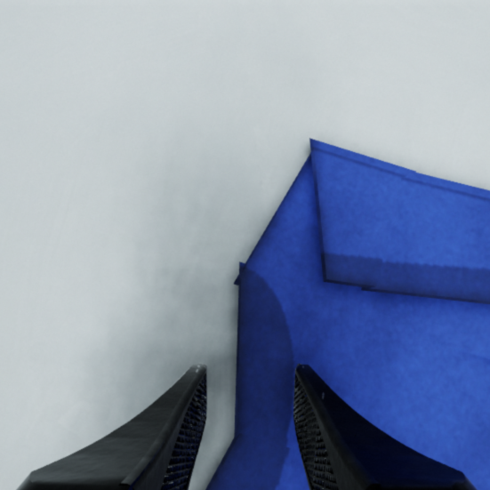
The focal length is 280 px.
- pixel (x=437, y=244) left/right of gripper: right
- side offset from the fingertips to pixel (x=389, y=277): 0.07 meters to the right
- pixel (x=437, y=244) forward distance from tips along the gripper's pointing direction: 0.03 meters
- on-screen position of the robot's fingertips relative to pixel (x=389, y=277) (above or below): below
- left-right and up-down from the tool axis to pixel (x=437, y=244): 0.09 meters to the right, then 0.05 meters up
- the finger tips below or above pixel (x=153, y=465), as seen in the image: above
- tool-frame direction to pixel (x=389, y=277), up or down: up
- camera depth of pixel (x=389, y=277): 0.14 meters
